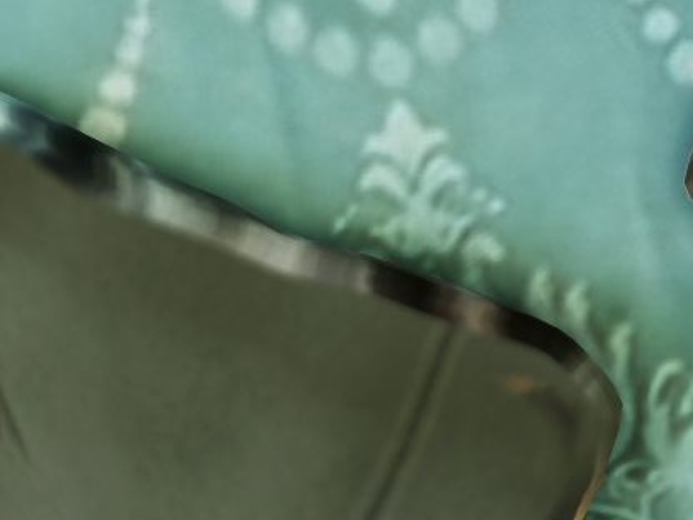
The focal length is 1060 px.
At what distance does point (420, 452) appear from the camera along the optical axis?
1.236 ft

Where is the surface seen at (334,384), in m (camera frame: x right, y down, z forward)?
(-0.004, 0.044, 0.379)

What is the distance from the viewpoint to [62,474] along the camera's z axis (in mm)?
390

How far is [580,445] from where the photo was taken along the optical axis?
0.38 meters

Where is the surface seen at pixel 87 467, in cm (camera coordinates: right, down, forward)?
(-9.2, 7.4, 38.7)

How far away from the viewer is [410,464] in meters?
0.38

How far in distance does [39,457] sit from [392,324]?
13.6 cm

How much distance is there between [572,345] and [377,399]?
0.07m

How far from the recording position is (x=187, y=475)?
0.38 m

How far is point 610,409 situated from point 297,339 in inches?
4.64

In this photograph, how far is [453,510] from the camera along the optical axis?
0.38m

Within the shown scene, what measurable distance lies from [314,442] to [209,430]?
38mm

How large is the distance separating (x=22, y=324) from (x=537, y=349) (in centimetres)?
18.6

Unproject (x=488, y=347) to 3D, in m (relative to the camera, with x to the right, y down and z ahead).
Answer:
(0.052, 0.032, 0.385)

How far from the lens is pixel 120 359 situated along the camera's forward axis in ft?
1.26

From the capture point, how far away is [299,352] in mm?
382

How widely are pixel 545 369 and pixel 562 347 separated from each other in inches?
0.40

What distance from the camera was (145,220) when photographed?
0.39m
